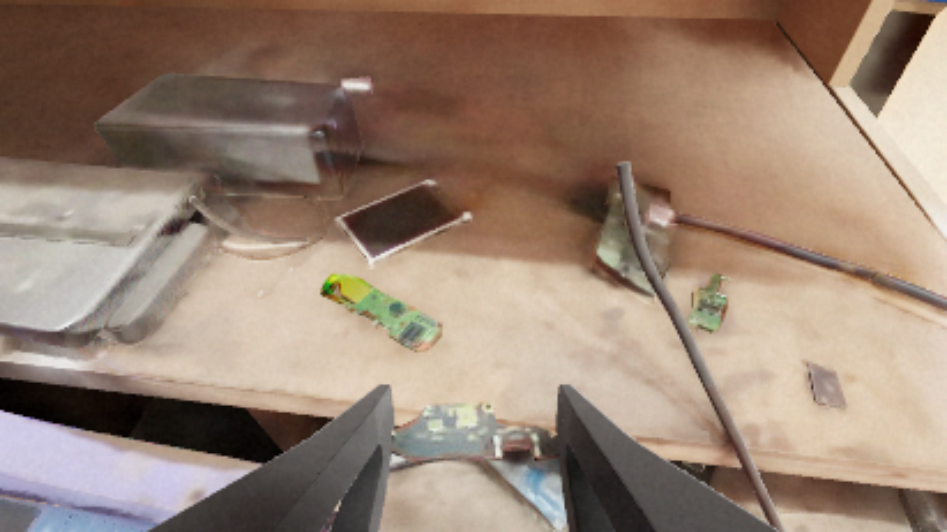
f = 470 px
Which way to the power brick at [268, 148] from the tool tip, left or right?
Left.
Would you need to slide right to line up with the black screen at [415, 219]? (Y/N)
N.
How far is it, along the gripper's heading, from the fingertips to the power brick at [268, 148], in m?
0.158 m.
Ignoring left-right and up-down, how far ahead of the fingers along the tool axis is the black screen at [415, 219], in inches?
5.6 in.
